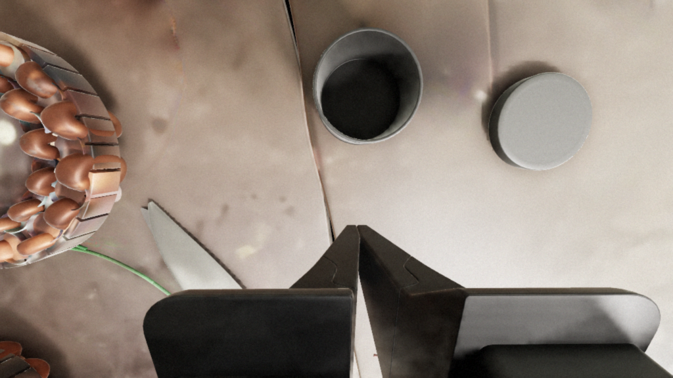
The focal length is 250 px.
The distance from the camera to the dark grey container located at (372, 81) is 16.8 cm.
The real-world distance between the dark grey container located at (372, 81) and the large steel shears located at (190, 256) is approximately 18.6 cm.
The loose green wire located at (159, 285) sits 19.8 cm from the camera.
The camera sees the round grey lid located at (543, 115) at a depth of 16.6 cm.
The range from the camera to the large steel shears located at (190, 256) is 19.0 cm.
